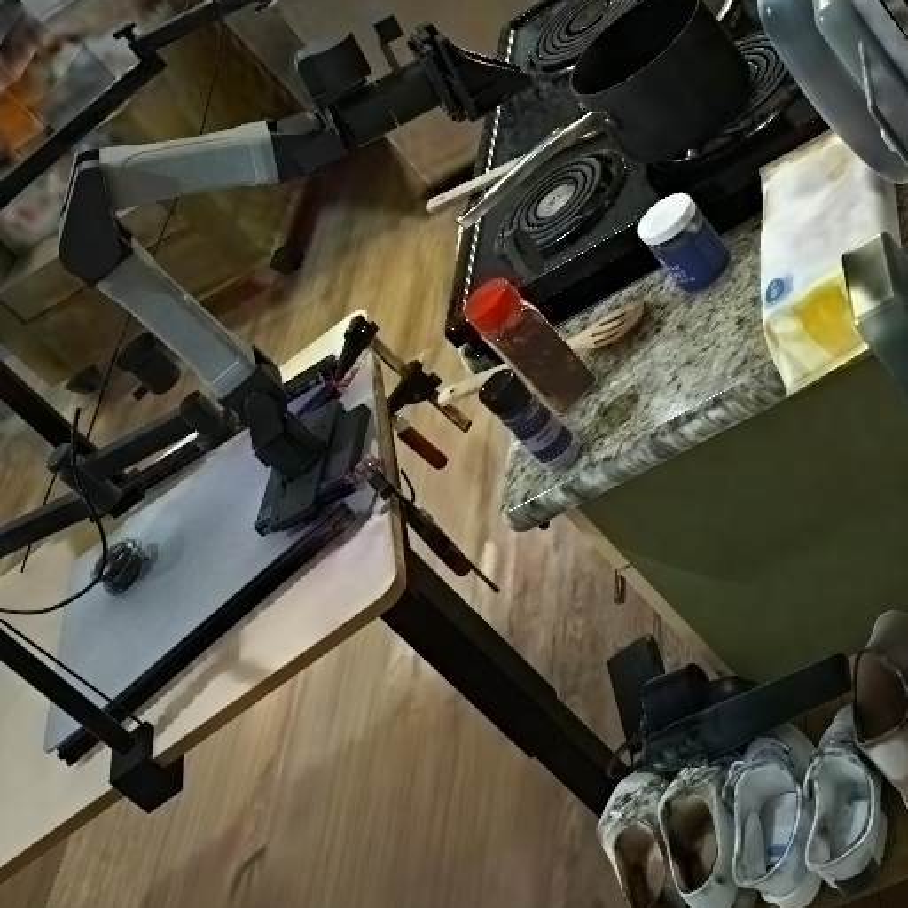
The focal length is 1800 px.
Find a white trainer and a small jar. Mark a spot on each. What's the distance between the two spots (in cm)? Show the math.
White trainer: pixel (837, 855), depth: about 171.8 cm
Small jar: pixel (564, 442), depth: about 178.7 cm
Offset across the image: about 47.2 cm
Depth offset = 178.7 - 171.8 = 6.9 cm
Total distance = sqrt(offset across the image^2 + depth offset^2) = sqrt(47.2^2 + 6.9^2) = 47.7 cm
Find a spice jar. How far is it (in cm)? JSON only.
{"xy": [564, 380], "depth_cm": 185.7}
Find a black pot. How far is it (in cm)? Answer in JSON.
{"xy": [651, 96], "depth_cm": 192.3}
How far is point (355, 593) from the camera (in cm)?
191.9
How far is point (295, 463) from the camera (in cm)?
210.7
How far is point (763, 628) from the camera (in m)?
1.971
